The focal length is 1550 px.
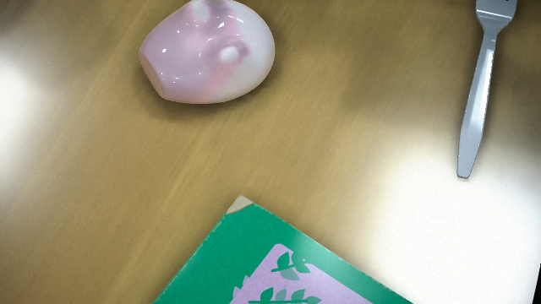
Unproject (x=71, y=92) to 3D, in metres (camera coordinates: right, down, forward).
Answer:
(-0.120, -0.036, 0.937)

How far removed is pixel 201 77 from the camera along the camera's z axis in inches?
36.05

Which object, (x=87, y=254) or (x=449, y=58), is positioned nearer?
(x=87, y=254)

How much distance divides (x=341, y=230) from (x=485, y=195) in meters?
0.09

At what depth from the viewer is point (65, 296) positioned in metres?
0.87

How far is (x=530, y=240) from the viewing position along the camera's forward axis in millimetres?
904

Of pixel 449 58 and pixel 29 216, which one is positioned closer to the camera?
pixel 29 216

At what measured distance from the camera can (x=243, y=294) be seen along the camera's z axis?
0.86 meters

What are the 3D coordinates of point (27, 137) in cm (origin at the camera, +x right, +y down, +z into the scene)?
(-14.4, -0.9, 92.1)

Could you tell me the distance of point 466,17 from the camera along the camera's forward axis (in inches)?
38.40

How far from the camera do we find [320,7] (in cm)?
97.4

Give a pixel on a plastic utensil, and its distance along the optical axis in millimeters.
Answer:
[503, 12], 973 millimeters

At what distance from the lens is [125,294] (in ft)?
2.88

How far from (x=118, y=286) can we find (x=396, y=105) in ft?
0.67

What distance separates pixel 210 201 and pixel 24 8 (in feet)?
0.58

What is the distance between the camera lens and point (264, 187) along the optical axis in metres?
0.91

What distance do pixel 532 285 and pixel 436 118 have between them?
119 mm
